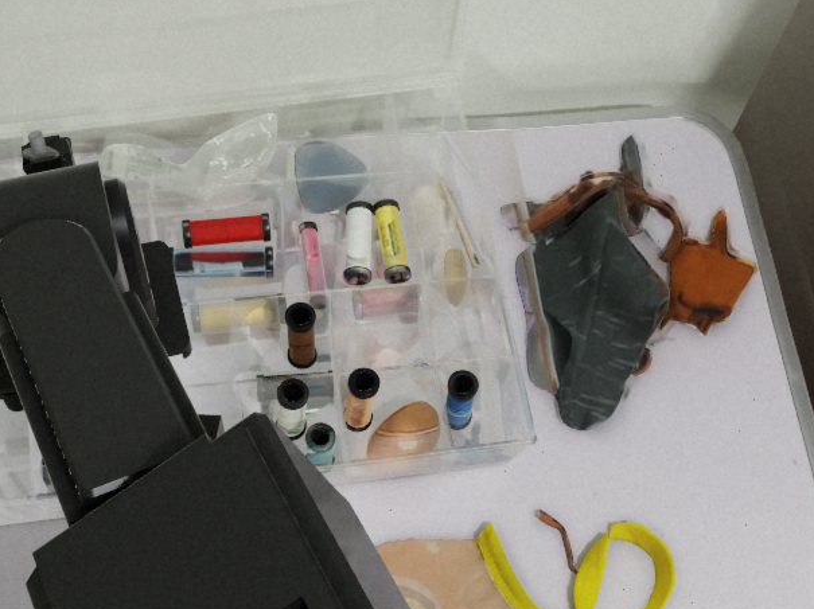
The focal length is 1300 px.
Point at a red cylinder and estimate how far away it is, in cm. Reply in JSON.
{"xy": [205, 231], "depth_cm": 83.1}
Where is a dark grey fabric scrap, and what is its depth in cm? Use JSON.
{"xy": [608, 301], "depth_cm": 83.1}
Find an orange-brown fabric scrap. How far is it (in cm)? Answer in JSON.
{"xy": [723, 281], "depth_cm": 85.6}
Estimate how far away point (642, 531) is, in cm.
78.2
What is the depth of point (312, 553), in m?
0.401
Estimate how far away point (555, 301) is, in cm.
83.8
